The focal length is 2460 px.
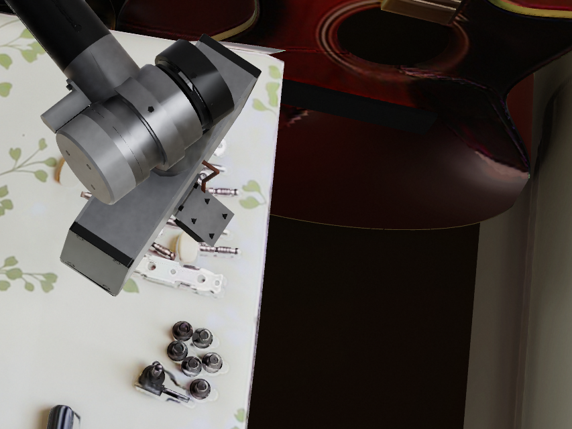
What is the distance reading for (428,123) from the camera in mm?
2212

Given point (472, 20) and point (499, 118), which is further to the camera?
point (499, 118)

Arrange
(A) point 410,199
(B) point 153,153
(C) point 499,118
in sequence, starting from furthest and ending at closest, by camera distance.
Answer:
(A) point 410,199, (C) point 499,118, (B) point 153,153

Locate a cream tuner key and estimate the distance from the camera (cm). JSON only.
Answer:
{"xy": [186, 242], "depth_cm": 170.2}

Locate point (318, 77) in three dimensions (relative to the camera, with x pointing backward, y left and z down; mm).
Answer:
(-2165, -28, -121)

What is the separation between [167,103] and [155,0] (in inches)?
34.43

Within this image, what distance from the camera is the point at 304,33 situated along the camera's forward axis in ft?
6.899

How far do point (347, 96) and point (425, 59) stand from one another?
0.164m

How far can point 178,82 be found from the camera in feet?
4.451

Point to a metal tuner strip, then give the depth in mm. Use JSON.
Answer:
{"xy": [167, 265], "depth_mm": 1698}

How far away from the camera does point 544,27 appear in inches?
81.26

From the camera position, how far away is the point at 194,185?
1563 mm

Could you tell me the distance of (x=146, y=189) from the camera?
4.906 ft

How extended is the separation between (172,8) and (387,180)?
0.285 m

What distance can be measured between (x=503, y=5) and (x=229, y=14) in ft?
0.806

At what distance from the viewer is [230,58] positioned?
1526 mm

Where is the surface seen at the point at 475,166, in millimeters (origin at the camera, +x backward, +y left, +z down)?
(-2285, -176, -45)

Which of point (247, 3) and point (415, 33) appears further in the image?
point (415, 33)

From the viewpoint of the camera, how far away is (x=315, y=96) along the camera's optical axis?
7.170 ft
